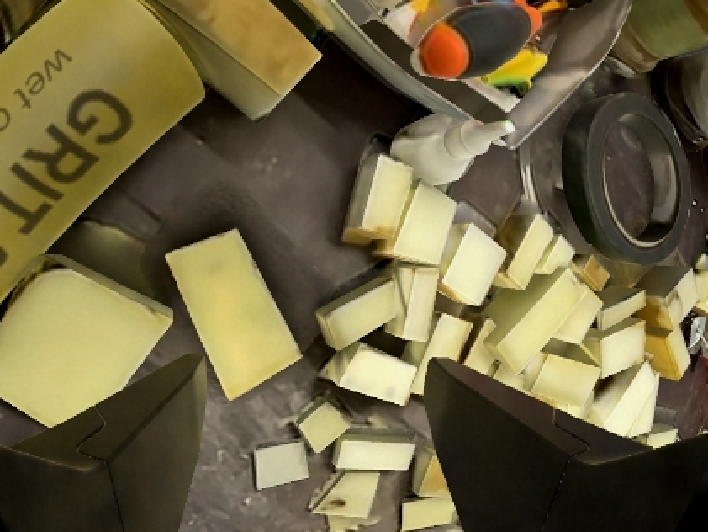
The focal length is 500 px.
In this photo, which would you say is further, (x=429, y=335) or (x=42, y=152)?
(x=429, y=335)

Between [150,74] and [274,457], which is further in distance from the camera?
[274,457]

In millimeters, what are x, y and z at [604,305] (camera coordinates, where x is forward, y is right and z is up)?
(273, 149, -20)

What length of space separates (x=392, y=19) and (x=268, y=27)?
53 millimetres

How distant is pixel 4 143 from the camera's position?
132mm

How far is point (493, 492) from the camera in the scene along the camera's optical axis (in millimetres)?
75

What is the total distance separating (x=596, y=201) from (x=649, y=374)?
11.6 cm

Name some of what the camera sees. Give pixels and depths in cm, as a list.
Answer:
- rolled abrasive paper (46, 147): 14.0 cm
- flat yellow foam block (204, 271): 20.2 cm
- pale yellow block (544, 293): 24.1 cm

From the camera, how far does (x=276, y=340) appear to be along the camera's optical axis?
0.214 metres

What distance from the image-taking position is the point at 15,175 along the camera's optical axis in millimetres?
136

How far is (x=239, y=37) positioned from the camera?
17.4 centimetres

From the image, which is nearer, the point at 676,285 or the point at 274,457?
the point at 274,457

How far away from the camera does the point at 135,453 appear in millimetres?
58

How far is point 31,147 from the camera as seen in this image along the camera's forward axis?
13.7 cm

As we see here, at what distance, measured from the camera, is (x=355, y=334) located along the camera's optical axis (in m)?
0.225

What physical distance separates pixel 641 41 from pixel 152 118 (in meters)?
0.295

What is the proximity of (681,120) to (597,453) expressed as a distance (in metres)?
0.349

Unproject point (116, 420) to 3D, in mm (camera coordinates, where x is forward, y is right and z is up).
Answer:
(62, -33, -21)
